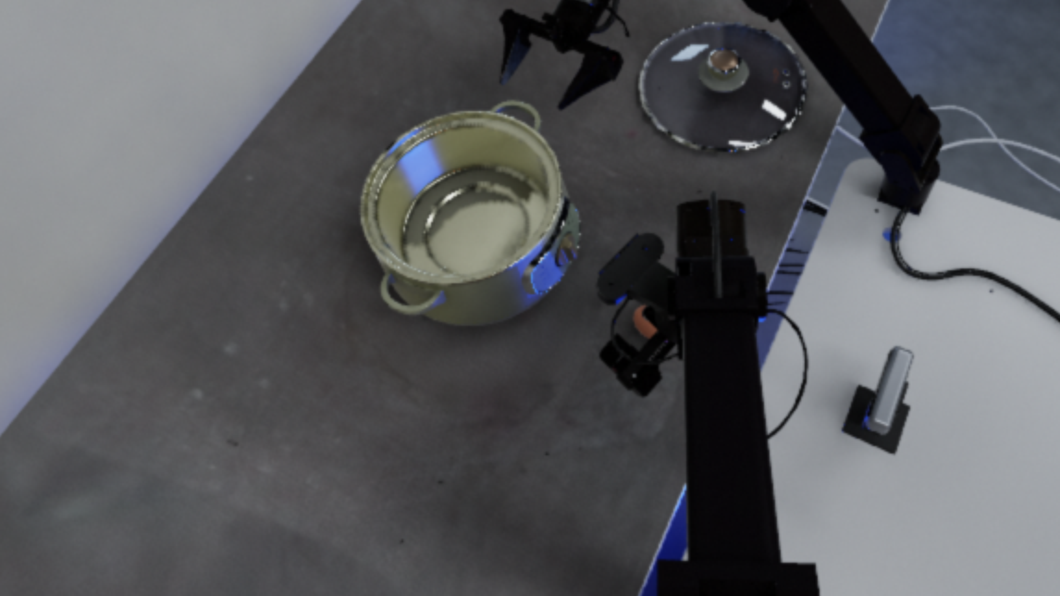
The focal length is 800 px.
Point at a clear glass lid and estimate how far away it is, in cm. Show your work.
Location: (720, 76)
Opposite edges: (640, 87), (808, 87)
Span in pixels = 808 − 640 = 168 px
Physical span ≈ 23.9 cm
Distance from the camera = focal length × physical span / span in pixels = 800 × 23.9 / 168 = 113.8 cm
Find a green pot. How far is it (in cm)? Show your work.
Location: (502, 223)
Opposite edges: (440, 116), (499, 321)
Span in pixels = √((499 − 440)² + (321 − 116)²) = 213 px
Physical span ≈ 27.0 cm
Distance from the camera = focal length × physical span / span in pixels = 800 × 27.0 / 213 = 101.4 cm
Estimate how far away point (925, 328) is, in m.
0.958
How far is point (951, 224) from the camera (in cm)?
102.5
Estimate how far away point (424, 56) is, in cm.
125.8
